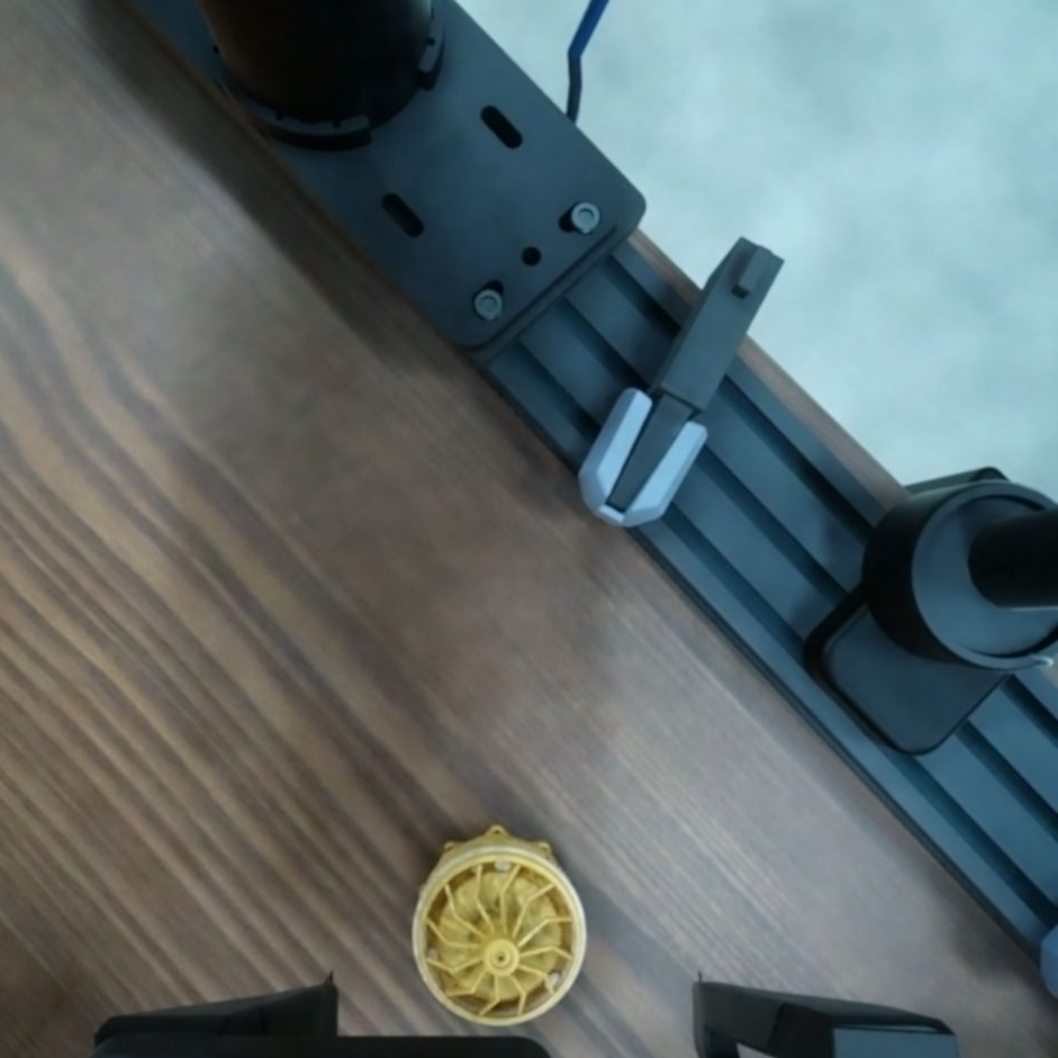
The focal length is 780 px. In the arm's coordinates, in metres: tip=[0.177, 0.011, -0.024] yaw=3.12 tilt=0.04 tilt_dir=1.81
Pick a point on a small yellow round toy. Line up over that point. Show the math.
Small yellow round toy: pixel (478, 959)
Spot straight below the gripper: (509, 959)
Gap right in the image ≈ -0.008 m
Gap up in the image ≈ -0.001 m
Image right, in the arm's axes = (cos(yaw), sin(yaw)) = (cos(3.12), sin(3.12)) = (-1.000, 0.022)
Image up, in the arm's axes = (-sin(yaw), cos(yaw)) = (-0.022, -1.000)
Move = gap right × image right + gap up × image up = -0.008 × (-1.000, 0.022) + (-0.001) × (-0.022, -1.000) = (0.008, 0.001) m
Goal = tip + move = (0.177, 0.011) + (0.008, 0.001) = (0.185, 0.012) m
Distance to move = √(0.008² + 0.001²) = 0.008 m
Lined up before the move (within 0.02 m)? 0.008 < 0.02, so yes
